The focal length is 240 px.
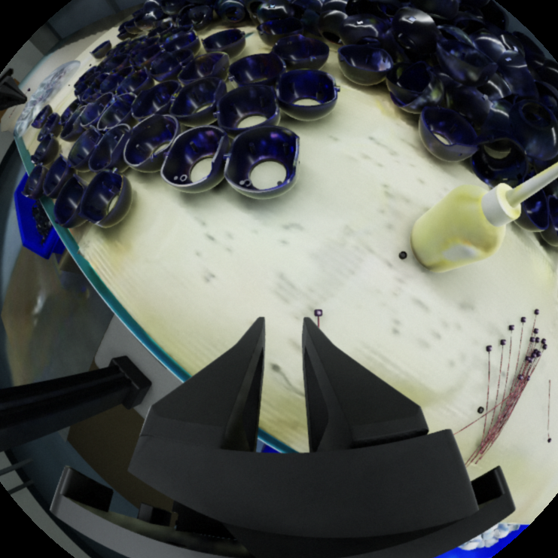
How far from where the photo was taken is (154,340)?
19.2 cm

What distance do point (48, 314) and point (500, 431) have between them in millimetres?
1983

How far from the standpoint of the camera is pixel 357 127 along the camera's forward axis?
19.8 cm

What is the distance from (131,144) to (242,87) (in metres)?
0.130

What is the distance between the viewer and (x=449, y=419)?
6.08 inches

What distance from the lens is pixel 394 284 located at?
0.581ft

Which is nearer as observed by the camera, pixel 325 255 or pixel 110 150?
pixel 325 255

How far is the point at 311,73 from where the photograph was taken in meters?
0.183

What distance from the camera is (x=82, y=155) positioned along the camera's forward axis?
0.746 feet

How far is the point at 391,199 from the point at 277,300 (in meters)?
0.131

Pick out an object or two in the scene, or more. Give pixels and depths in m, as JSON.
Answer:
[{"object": "dark blue housing", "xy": [46, 151], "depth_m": 0.227}, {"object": "yellow glue bottle", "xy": [436, 239], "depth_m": 0.134}, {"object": "dark blue shell", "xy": [257, 147], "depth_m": 0.192}]

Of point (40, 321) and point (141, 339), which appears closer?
point (141, 339)

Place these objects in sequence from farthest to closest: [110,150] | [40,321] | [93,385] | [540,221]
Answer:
1. [40,321]
2. [93,385]
3. [110,150]
4. [540,221]

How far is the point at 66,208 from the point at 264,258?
268mm

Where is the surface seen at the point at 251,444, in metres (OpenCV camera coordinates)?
(-0.011, 0.066, 0.080)

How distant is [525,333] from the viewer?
15.2 cm

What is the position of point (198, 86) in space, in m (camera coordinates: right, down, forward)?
(-0.093, -0.218, 0.201)

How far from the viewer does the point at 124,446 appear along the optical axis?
89.8cm
